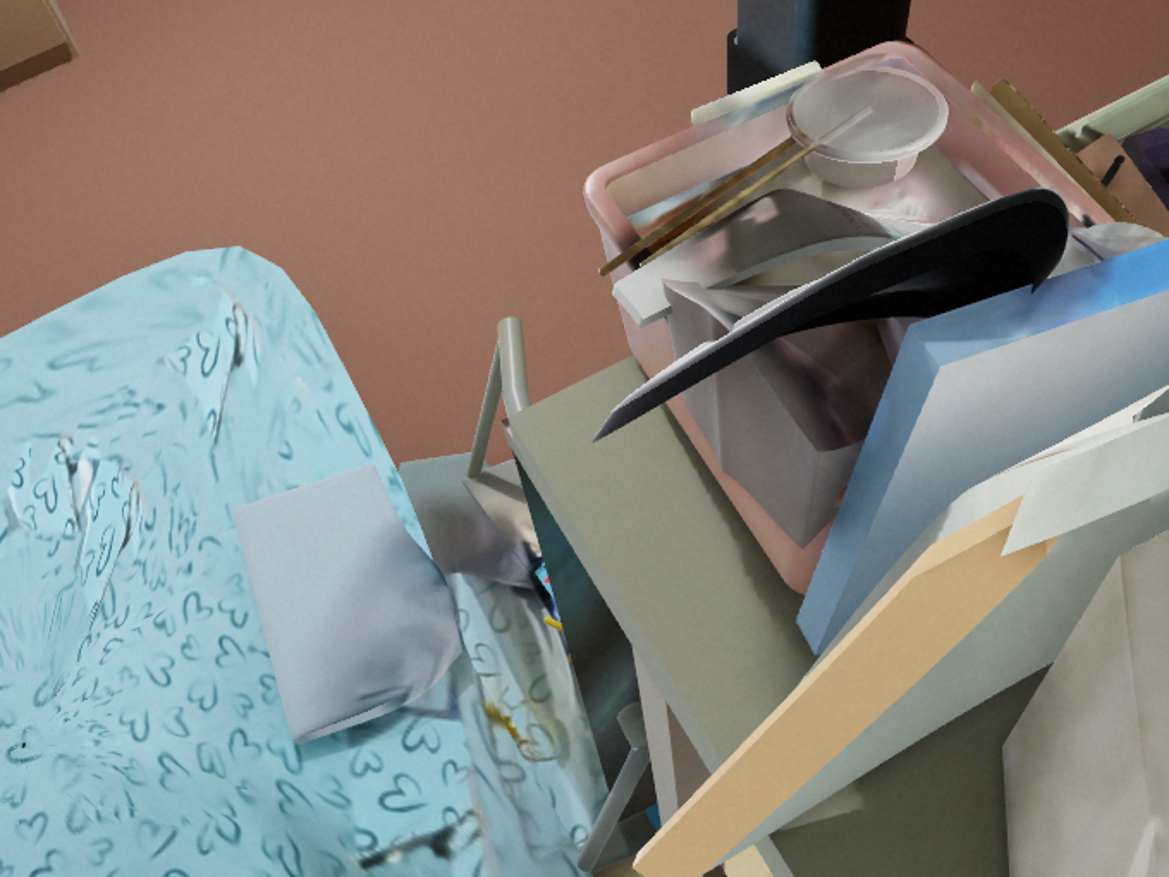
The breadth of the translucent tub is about 82 mm.
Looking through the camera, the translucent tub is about 604 mm away.
